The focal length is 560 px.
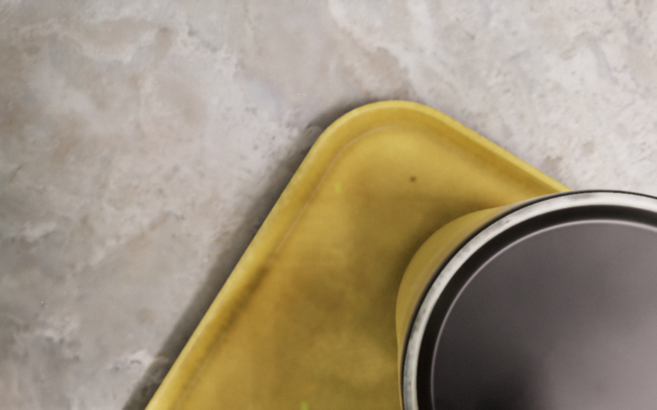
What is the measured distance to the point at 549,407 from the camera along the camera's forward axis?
112 millimetres

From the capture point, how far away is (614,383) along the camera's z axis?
0.111m

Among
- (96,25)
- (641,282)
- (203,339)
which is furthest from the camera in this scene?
(96,25)

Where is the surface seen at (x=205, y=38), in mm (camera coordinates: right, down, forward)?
(-50, -68, 227)

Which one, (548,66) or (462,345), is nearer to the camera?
(462,345)

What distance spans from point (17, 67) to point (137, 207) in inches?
3.19

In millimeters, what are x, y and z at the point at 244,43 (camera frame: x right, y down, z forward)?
(-34, -66, 225)

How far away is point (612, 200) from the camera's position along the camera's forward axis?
109 millimetres

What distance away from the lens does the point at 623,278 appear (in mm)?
111

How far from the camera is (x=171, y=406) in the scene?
0.215m

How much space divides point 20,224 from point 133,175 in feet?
0.172

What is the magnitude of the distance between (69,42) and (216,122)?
0.073 metres

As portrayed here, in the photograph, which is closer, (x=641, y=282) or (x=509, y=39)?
(x=641, y=282)

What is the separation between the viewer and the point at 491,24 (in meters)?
0.215

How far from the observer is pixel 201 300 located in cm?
22.1

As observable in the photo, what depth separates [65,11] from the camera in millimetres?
235

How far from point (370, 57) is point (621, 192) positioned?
0.130 m

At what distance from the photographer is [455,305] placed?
114 mm

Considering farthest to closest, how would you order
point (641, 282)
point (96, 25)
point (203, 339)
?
point (96, 25) > point (203, 339) > point (641, 282)

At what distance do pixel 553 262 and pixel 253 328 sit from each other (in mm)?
131

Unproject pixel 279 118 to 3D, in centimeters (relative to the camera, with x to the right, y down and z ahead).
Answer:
(-2.0, -3.5, 22.2)

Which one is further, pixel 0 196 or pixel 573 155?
pixel 0 196

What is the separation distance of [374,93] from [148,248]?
0.360 ft
